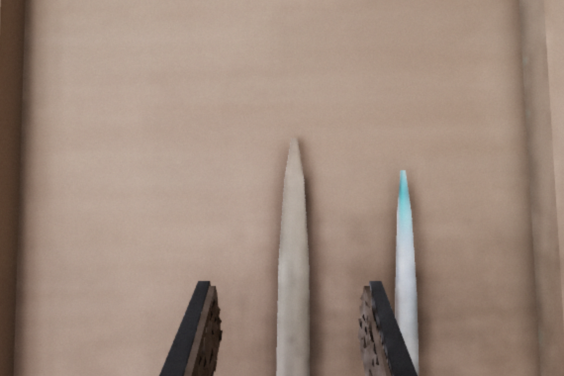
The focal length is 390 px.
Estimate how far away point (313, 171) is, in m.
0.182
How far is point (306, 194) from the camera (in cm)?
18.2
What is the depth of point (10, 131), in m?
0.176
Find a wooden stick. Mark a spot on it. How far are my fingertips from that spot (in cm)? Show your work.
Where the fingertips would meet: pixel (289, 311), depth ≈ 13.6 cm
Wooden stick: pixel (292, 333), depth ≈ 17.0 cm
Forward = object depth - fingertip depth = 17.0 - 13.6 = 3.4 cm
Right of the fingertips ≈ 0.1 cm
Down from the fingertips ≈ 2.3 cm
Straight-line distance = sqrt(forward^2 + right^2 + down^2) = sqrt(3.4^2 + 0.1^2 + 2.3^2) = 4.1 cm
